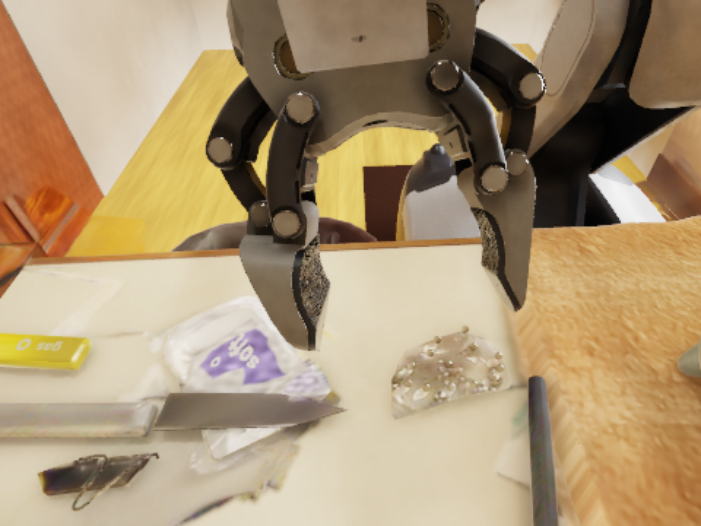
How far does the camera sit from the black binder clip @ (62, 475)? 23.6 cm
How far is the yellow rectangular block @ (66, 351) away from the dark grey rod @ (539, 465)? 28.3 cm
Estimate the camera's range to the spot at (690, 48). 47.0 cm
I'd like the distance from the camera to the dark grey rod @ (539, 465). 21.7 cm
